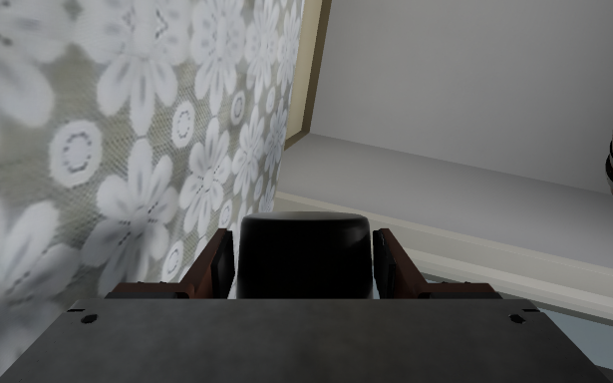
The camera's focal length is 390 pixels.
Question: The surface at (471, 229) — depth?
A. 1.84 meters
B. 1.20 meters
Answer: A

Question: The surface at (494, 320) — depth?
A. 0.11 meters
B. 0.18 meters
Answer: A

Question: The surface at (330, 309) — depth?
A. 0.05 meters
B. 0.07 meters
C. 0.12 meters
D. 0.03 meters
Answer: C

